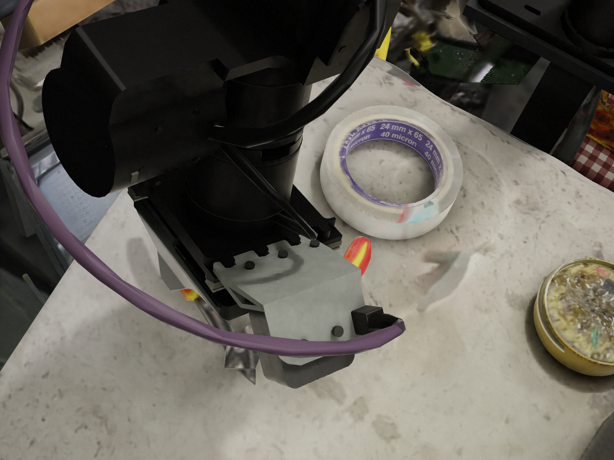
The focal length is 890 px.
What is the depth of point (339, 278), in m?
0.434
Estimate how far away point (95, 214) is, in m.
1.542
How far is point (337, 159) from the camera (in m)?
0.638
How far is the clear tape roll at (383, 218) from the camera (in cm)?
63.8
